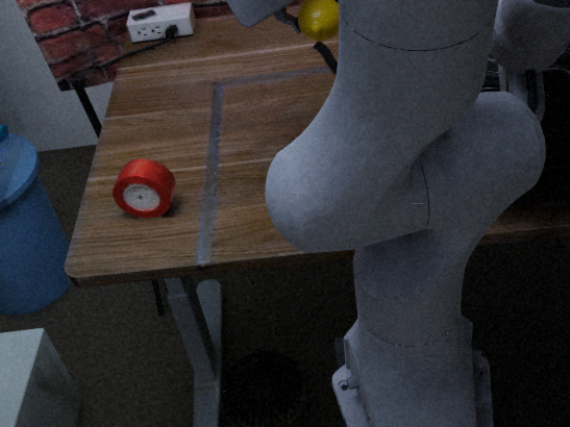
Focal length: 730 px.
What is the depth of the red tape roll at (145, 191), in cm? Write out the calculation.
True size ≈ 9.0 cm
Edges: (116, 179), (172, 197)
Size in the image = √((172 − 116)² + (197 − 179)²) = 59 px
Depth = focal length × true size / size in the image = 730 × 9.0 / 59 = 111.4 cm
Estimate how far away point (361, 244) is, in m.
0.631
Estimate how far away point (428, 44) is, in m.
0.472
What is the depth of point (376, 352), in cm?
77.0
